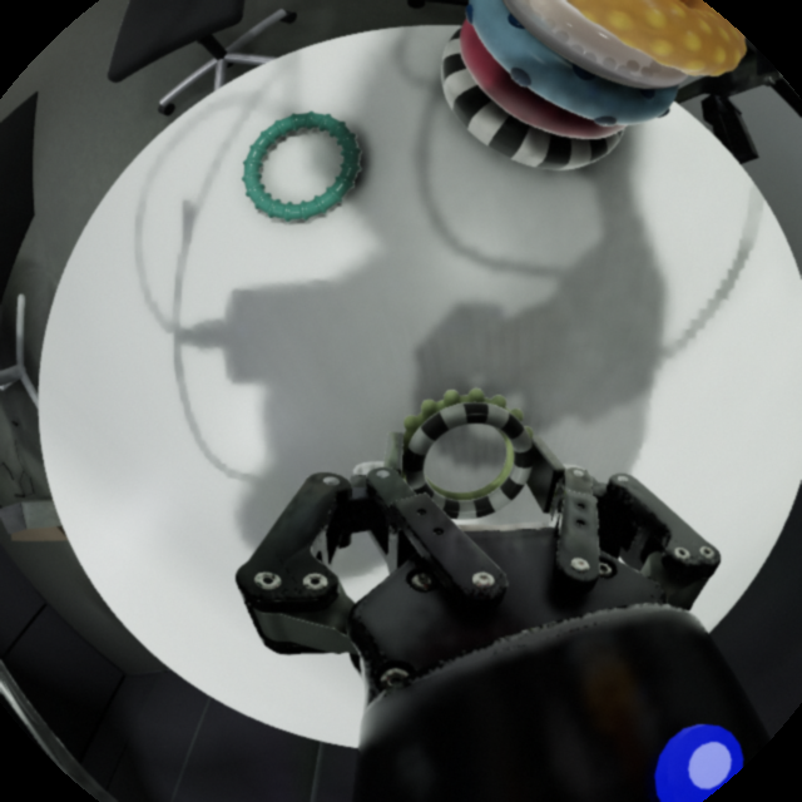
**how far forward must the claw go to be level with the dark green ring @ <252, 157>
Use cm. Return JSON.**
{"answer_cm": 1.0}

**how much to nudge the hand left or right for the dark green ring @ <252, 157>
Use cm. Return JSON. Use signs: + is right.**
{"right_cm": -10.7}

